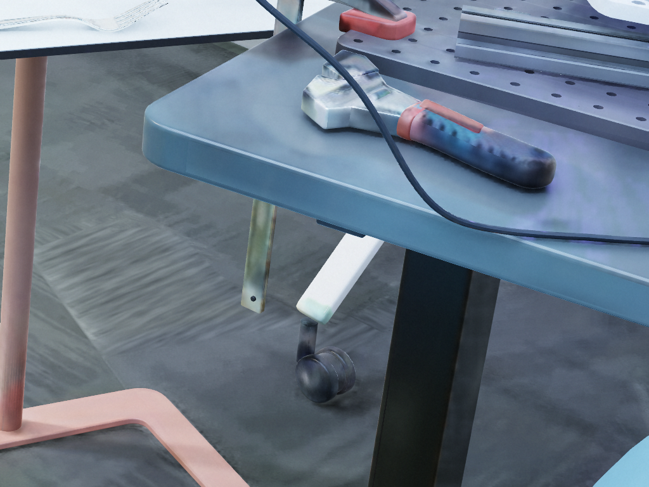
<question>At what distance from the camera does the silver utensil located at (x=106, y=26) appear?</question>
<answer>I'd estimate 1.39 m.</answer>
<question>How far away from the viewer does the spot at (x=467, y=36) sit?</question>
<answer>That's 1.00 m.</answer>
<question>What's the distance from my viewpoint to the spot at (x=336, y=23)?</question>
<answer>Its depth is about 1.07 m.</answer>
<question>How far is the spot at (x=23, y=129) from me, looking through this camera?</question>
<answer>I'd estimate 1.72 m.</answer>
